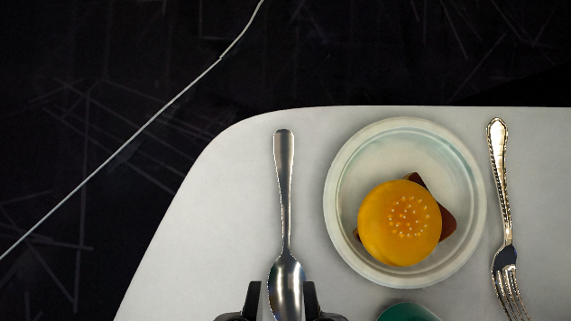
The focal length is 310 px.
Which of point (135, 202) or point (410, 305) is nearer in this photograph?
point (410, 305)

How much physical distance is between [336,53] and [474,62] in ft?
1.70

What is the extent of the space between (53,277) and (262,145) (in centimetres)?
102.1

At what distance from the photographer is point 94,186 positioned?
0.97 m

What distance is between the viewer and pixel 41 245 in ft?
3.09

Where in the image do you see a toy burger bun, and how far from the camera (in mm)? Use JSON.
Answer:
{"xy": [411, 228], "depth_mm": 254}

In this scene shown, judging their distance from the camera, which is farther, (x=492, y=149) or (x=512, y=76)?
(x=512, y=76)

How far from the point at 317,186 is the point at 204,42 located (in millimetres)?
906

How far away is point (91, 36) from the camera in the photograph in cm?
99.2

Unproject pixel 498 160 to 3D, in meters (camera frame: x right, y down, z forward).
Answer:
(0.207, 0.000, 0.299)

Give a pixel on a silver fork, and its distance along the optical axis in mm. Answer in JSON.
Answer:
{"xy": [509, 256], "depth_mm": 291}

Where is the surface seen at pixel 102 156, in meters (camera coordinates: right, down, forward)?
(-0.578, -0.013, 0.974)

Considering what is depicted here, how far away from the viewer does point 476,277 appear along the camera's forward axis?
0.29 meters

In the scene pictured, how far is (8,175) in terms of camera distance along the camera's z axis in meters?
0.94

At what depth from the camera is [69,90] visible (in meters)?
0.97

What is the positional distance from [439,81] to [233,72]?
735mm

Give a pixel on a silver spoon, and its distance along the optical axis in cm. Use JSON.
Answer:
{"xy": [281, 270], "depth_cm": 27.1}

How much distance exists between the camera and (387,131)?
27.6 cm

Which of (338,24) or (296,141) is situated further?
(338,24)

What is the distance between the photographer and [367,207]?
25.9 cm
